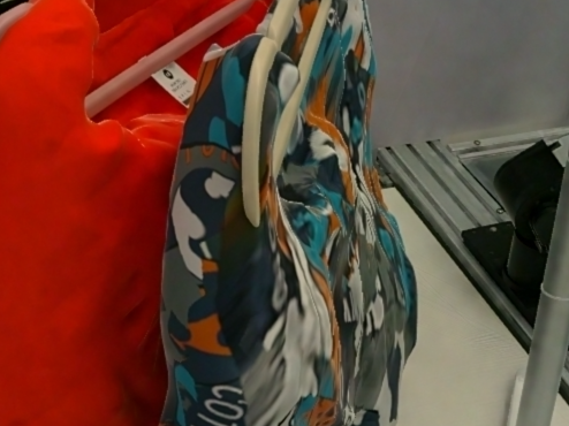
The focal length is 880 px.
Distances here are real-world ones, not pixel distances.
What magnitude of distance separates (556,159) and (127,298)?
549 mm

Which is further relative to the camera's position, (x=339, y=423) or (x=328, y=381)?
(x=339, y=423)

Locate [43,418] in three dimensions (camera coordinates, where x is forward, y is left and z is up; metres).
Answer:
(0.435, 0.121, -0.103)

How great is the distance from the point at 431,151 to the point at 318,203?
75.0 centimetres

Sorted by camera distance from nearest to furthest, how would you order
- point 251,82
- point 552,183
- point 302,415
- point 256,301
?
point 251,82, point 256,301, point 302,415, point 552,183

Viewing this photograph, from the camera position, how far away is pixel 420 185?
1130 mm

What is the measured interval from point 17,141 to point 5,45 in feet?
0.130

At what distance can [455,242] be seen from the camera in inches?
40.27

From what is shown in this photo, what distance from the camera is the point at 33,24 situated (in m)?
0.374

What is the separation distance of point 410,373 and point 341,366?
0.356m

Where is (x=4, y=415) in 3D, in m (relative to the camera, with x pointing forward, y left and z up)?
(0.430, 0.139, -0.100)

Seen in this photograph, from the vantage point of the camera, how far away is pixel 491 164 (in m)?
1.161

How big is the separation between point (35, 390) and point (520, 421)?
35.0 centimetres

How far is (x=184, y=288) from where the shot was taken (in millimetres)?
375

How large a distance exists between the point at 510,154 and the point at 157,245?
824mm

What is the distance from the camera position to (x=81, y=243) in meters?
0.408

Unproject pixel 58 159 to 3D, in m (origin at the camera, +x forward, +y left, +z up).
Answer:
(0.383, 0.099, 0.023)

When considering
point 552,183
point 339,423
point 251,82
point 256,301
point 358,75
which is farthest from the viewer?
point 552,183

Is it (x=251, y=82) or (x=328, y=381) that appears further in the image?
(x=328, y=381)

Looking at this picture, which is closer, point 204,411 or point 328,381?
point 204,411

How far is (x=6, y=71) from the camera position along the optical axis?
1.192ft

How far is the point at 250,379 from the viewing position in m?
0.387

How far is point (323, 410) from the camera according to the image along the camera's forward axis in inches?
17.63
